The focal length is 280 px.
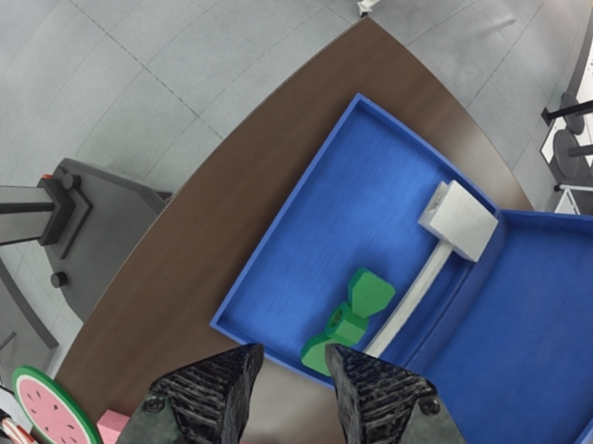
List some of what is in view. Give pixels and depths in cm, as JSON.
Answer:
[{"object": "white wheeled rack", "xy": [563, 206], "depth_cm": 102.3}, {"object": "post", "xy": [563, 151], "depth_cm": 107.2}, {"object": "green bow", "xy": [347, 317], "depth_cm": 14.7}, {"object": "tripod stand", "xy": [7, 342], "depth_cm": 88.5}, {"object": "watermelon disc", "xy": [54, 425], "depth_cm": 16.3}]

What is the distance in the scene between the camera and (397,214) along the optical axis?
16.6 cm

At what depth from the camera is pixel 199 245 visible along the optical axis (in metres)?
0.166

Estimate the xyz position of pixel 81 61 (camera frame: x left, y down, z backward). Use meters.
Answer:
(1.118, -0.837, -0.977)

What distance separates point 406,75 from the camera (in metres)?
0.164

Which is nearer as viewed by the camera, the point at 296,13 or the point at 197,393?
the point at 197,393

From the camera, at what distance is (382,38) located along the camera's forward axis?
0.162 meters

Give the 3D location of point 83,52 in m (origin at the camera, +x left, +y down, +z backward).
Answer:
(1.123, -0.896, -0.974)

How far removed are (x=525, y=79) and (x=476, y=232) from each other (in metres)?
1.724

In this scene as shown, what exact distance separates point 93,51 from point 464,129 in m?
1.635

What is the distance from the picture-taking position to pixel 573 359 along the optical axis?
70mm

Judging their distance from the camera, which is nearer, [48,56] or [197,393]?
[197,393]

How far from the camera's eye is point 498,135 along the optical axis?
1085mm

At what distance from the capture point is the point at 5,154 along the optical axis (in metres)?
0.979

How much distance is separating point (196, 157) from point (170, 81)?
38.0 cm

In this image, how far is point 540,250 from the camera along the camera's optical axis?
124 mm

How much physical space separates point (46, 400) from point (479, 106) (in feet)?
5.376

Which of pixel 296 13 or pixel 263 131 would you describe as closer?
pixel 263 131
